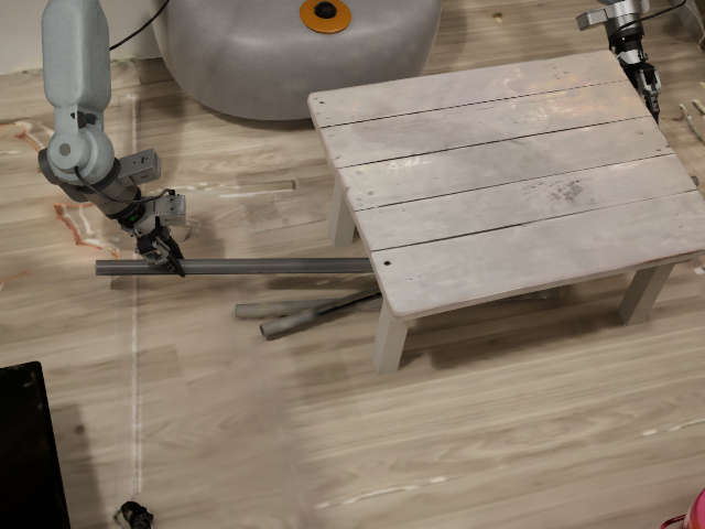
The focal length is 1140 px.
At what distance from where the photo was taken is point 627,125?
6.523 ft

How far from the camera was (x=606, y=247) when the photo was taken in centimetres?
181.4

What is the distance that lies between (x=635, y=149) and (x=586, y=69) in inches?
7.81

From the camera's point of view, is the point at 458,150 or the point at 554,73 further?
the point at 554,73

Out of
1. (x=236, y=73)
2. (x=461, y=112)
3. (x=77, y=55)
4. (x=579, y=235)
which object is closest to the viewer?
(x=77, y=55)

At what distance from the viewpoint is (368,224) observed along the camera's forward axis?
1791 mm

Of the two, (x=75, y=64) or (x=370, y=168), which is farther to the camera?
(x=370, y=168)

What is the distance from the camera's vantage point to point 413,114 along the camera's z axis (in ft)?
6.394

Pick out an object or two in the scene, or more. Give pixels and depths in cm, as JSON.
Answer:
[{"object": "long gray pipe", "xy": [355, 262], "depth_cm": 195.1}]

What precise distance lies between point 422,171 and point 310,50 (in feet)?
1.222

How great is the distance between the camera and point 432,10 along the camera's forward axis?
7.200 feet

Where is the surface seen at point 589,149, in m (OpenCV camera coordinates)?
(0.403, -0.195, 1.943)

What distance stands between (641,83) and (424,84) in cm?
46.1

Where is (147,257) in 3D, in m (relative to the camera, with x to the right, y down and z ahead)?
(-0.332, -0.012, 1.850)

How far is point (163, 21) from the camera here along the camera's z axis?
2159 millimetres

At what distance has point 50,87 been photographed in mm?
1681

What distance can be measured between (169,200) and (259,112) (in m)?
0.419

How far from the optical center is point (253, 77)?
210.6 centimetres
